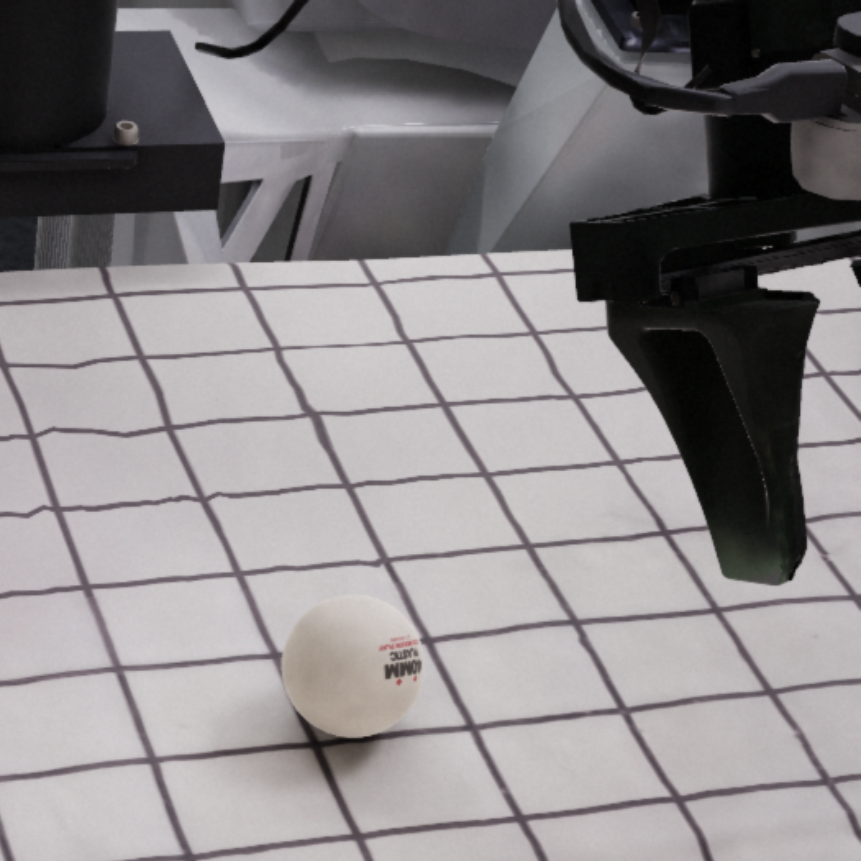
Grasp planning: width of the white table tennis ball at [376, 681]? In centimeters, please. Approximately 4.0 centimeters.
